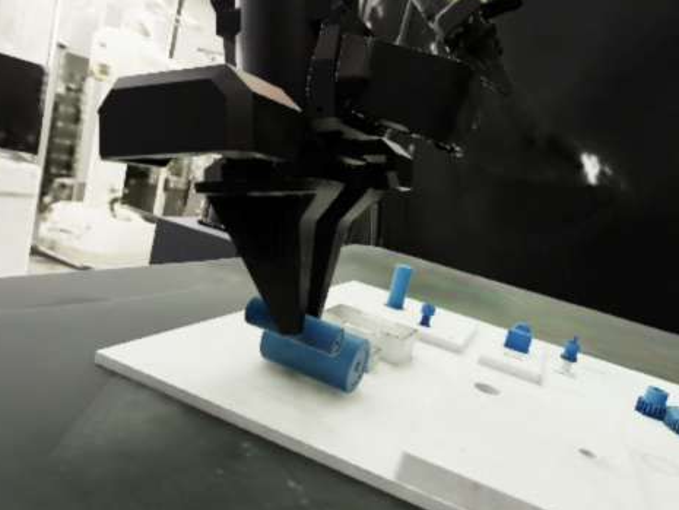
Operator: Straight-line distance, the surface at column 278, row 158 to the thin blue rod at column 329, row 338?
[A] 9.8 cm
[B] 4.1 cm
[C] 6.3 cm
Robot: [A] 9.8 cm
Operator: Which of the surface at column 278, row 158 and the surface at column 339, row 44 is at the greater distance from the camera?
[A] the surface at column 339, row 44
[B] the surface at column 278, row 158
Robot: [A] the surface at column 339, row 44
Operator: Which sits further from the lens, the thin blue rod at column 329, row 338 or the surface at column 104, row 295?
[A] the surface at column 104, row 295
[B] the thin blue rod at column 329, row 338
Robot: [A] the surface at column 104, row 295
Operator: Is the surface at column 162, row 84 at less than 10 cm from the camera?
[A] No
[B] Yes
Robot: [A] No
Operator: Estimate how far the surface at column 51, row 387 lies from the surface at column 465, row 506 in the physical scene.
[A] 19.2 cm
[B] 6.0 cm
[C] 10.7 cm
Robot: [A] 19.2 cm
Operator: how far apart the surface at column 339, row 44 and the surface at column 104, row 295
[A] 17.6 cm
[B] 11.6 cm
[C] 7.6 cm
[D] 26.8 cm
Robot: [D] 26.8 cm
